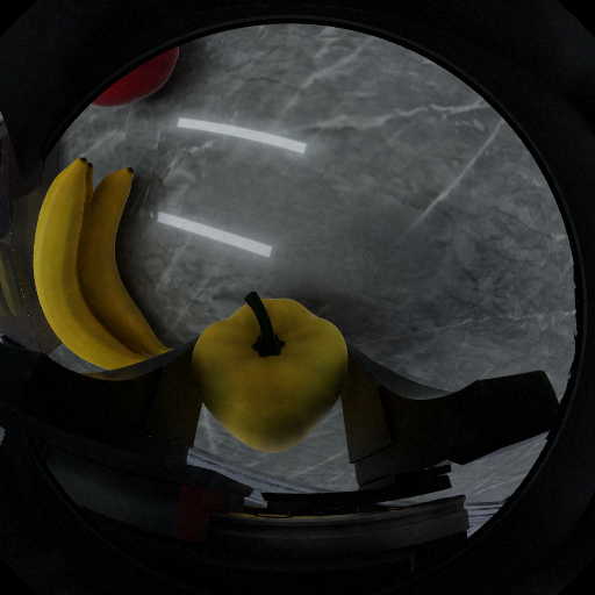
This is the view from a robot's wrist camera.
* **farther one between the yellow fake bananas at pixel (94,322) and the yellow fake bell pepper at pixel (245,368):** The yellow fake bananas.
* **the yellow fake bell pepper at pixel (245,368) → the yellow fake bananas at pixel (94,322) length:** 13.9 cm.
* **the spot at pixel (343,456) distance from the spot at pixel (499,352):** 18.3 cm.
* **sensor-to-spot at pixel (272,478) distance:** 28.8 cm.
* **depth to the spot at pixel (203,250):** 18.0 cm.
* **the spot at pixel (343,456) z distance from camera:** 24.8 cm.
